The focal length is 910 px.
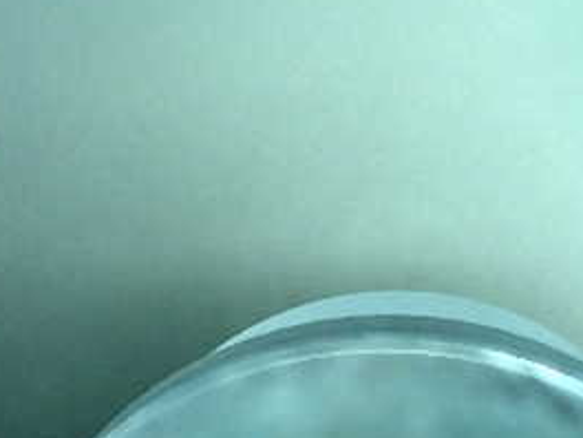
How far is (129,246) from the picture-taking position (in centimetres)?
15.3

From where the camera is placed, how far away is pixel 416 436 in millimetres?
69

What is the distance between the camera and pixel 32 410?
0.527 feet

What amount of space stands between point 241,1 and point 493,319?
0.079 meters

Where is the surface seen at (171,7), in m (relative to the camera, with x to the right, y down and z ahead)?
(-0.018, -0.033, 0.146)

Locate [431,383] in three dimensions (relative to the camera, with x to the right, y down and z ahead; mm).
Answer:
(11, 12, 68)

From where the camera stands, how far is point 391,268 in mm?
148

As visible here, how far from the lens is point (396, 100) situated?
0.470 ft

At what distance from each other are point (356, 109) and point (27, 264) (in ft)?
0.195

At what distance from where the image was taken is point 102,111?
150 millimetres

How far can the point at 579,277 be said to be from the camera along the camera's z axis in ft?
0.473

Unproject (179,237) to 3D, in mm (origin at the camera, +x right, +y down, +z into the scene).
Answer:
(-18, 3, 152)

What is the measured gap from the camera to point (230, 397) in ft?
0.231

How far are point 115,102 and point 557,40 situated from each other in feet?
0.231

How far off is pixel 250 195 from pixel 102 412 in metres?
0.045

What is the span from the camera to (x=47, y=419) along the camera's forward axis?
0.526 feet

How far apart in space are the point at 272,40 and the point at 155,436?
0.281 feet
